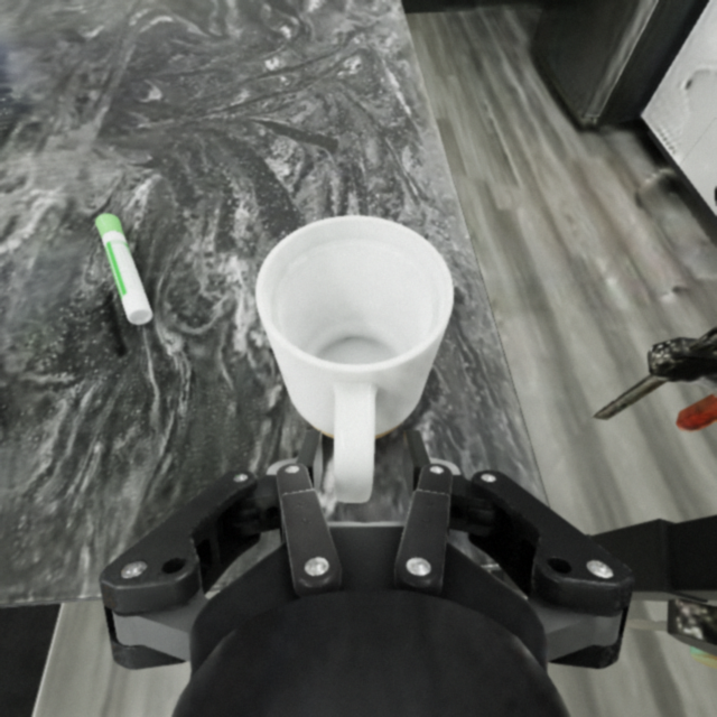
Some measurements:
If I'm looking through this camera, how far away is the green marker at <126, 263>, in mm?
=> 312
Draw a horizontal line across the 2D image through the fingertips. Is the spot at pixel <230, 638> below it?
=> yes
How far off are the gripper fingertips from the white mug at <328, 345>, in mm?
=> 92
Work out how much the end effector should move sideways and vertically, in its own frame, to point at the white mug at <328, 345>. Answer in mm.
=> 23 to the left / 36 up
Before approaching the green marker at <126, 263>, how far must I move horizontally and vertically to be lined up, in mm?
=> 186 to the left / 91 up
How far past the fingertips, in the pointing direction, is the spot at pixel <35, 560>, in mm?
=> 6
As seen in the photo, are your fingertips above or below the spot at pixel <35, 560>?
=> above
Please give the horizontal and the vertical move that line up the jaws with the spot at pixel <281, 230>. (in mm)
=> 71 to the left / 121 up
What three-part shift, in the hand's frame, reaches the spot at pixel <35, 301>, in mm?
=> 260 to the left / 62 up / 131 forward
